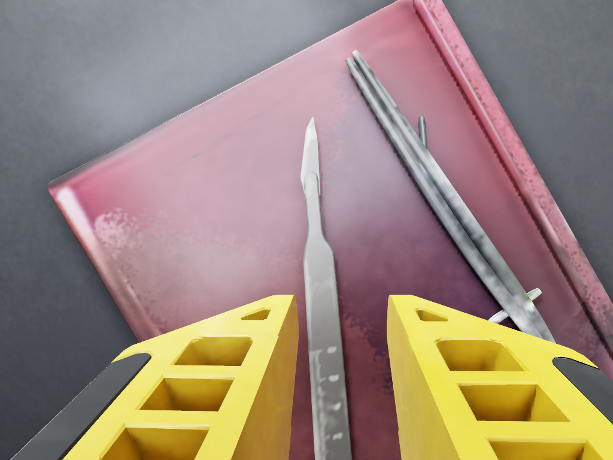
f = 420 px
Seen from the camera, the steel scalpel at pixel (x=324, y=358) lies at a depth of 14.1 cm.
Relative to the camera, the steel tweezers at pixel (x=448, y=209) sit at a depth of 14.0 cm.
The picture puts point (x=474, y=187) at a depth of 14.4 cm.
